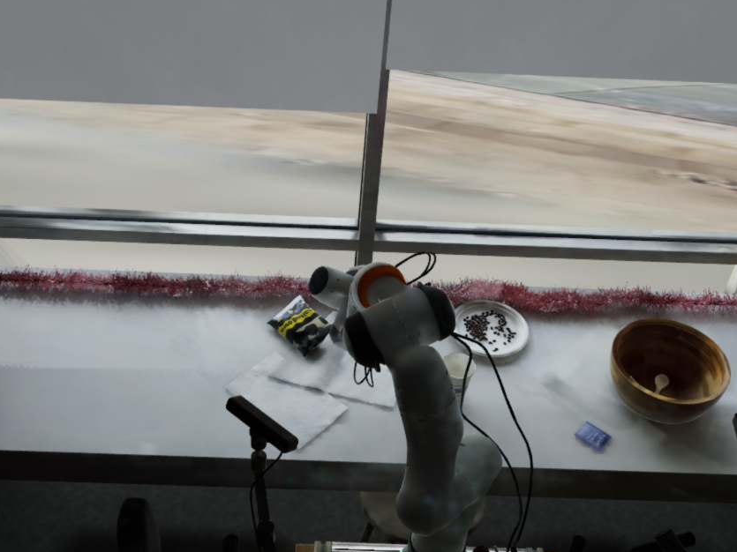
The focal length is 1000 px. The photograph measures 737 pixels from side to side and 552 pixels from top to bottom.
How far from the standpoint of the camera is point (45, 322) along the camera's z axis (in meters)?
2.699

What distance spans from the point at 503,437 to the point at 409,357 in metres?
0.799

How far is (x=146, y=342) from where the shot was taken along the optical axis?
2670 millimetres

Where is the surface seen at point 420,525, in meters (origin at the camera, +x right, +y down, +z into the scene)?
(0.096, 0.462, 1.853)

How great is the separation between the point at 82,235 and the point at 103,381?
21.97 inches

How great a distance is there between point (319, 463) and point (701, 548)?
1.547 metres

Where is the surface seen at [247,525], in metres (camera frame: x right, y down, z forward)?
(-0.393, 0.813, 3.232)

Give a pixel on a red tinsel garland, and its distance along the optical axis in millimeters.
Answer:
(560, 297), 2869 millimeters

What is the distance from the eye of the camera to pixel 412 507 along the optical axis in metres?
1.852

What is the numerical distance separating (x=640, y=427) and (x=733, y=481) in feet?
0.822

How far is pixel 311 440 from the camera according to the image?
2.466 metres

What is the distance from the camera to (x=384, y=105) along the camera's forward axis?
2643mm

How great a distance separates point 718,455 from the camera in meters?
2.526

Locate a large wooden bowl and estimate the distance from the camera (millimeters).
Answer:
(690,376), 2669 millimeters

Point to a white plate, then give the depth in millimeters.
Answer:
[469, 309], 2836 millimeters

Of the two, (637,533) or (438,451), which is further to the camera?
(637,533)

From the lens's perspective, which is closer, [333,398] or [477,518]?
[333,398]

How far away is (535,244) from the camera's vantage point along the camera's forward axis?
3.000 m

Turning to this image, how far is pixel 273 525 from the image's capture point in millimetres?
1920

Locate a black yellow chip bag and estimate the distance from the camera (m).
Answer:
(304, 324), 2.689 m

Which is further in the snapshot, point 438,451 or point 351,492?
point 351,492
